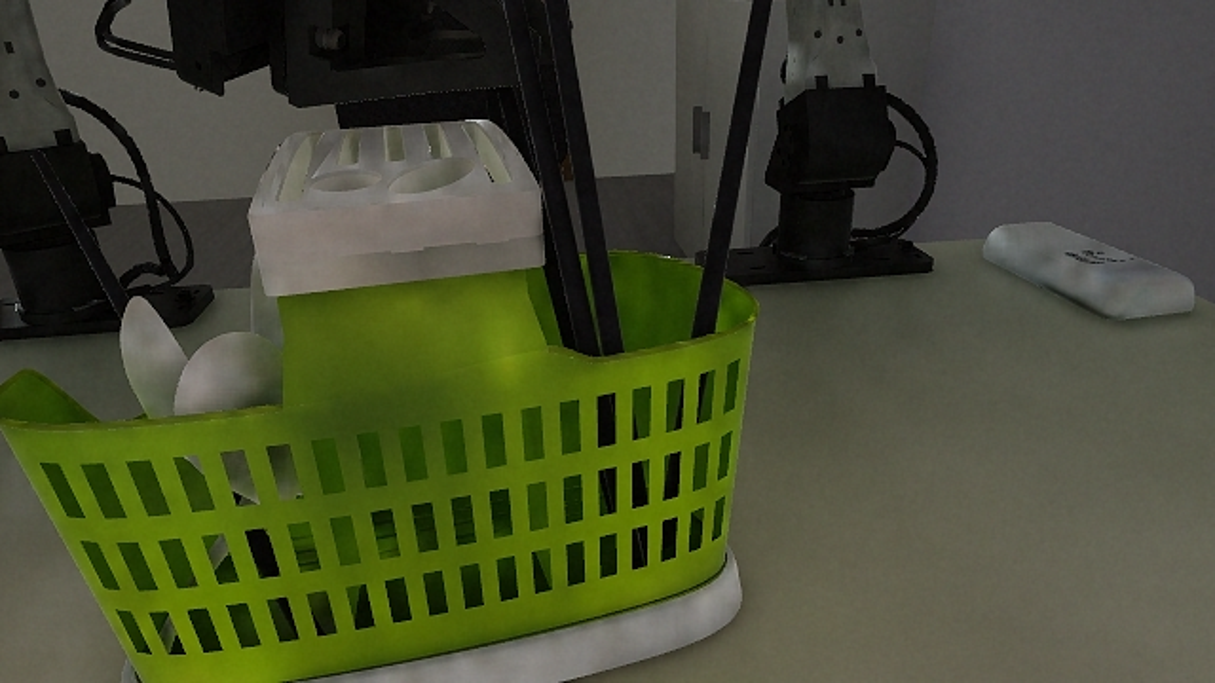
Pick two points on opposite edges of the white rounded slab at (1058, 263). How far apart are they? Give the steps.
Physical span: about 16.1 cm
Edge pixels: (989, 236), (1182, 312)
Span in pixels = sqrt((1182 - 989)^2 + (312 - 236)^2) = 207 px
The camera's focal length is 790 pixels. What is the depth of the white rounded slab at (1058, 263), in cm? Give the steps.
Depth = focal length * physical span / span in pixels = 790 * 16.1 / 207 = 61.4 cm
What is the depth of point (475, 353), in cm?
23.4
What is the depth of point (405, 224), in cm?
21.1
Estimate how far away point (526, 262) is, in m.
0.223
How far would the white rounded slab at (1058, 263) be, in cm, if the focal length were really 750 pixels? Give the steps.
Depth = focal length * physical span / span in pixels = 750 * 16.1 / 207 = 58.3 cm
